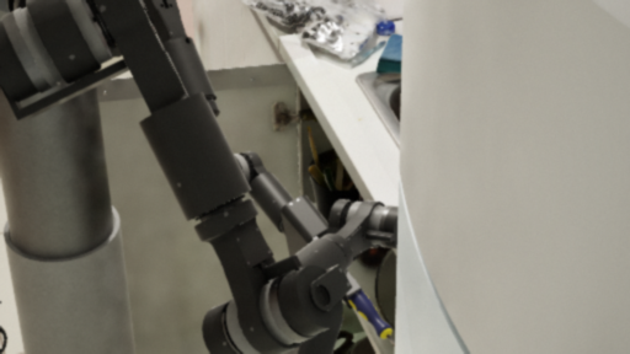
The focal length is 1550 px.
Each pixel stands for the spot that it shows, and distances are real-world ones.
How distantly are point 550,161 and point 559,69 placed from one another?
0.088 meters

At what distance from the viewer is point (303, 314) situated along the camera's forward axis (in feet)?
5.569

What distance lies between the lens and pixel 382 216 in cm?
204.0

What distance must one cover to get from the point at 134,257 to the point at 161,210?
115 millimetres

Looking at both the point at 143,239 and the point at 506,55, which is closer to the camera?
the point at 506,55

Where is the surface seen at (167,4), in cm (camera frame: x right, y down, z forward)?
(-23.0, -27.0, 242.8)

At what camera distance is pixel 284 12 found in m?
2.721

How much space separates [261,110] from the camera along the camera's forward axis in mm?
2724

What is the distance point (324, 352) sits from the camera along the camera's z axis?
6.473 ft

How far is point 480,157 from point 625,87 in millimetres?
287

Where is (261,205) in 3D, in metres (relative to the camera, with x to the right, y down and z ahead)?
(-0.080, 0.043, 2.333)

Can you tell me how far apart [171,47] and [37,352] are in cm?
52.9

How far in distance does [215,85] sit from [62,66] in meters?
0.961

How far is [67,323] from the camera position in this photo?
7.875 ft

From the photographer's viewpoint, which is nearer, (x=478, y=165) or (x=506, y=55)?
(x=506, y=55)

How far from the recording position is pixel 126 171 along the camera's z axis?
2.757 meters

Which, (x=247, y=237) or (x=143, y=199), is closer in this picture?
(x=247, y=237)

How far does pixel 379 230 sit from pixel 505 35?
0.759 metres

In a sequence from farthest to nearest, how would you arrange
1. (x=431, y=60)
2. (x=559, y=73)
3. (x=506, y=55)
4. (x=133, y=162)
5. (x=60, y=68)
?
(x=133, y=162)
(x=60, y=68)
(x=431, y=60)
(x=506, y=55)
(x=559, y=73)

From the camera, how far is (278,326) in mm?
1719

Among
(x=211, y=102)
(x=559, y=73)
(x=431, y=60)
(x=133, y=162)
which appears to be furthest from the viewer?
(x=133, y=162)

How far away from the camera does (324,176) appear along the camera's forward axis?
271.3 cm

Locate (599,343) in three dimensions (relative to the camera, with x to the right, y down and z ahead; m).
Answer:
(0.235, 0.137, 1.281)
